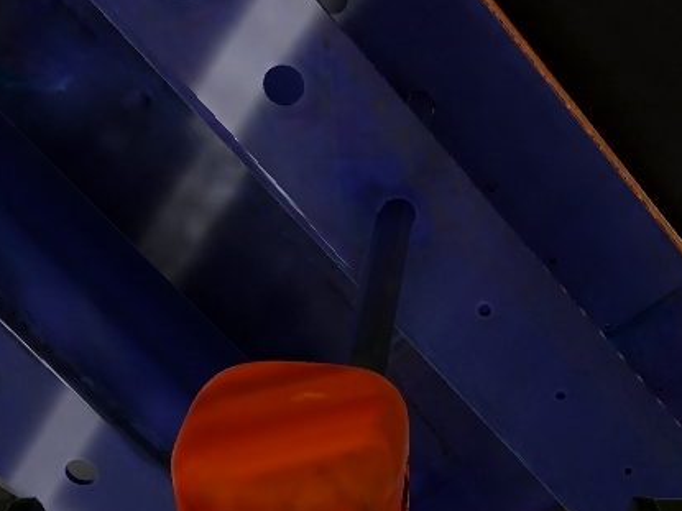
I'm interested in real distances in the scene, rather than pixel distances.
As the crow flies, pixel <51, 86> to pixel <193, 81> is 3.7 inches.
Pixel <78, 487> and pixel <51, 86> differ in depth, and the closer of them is pixel <78, 487>.
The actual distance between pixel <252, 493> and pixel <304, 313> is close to 7.4 inches.
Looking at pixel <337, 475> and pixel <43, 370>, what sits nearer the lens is pixel <337, 475>.
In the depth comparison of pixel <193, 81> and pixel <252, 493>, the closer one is pixel <252, 493>.
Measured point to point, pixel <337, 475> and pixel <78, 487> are 4.9 inches apart.
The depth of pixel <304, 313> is 10.6 inches.
